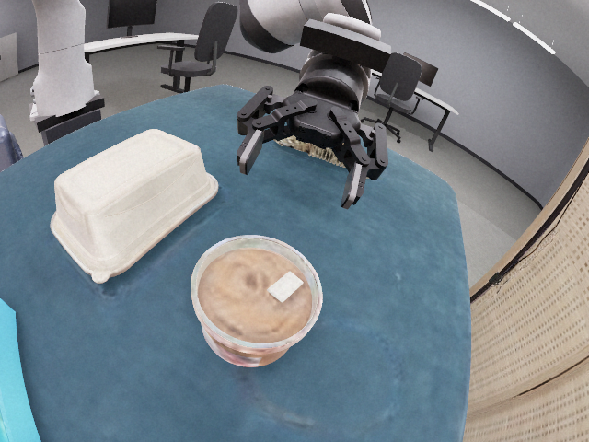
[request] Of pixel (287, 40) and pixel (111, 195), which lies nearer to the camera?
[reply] Pixel (111, 195)
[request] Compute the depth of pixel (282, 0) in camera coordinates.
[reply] 23.7 cm
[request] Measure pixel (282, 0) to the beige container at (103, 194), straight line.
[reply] 30.3 cm
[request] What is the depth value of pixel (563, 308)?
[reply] 39.0 cm
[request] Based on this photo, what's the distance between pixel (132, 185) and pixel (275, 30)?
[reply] 26.6 cm
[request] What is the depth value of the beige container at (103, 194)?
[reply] 17.1 cm
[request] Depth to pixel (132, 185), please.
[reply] 18.5 cm
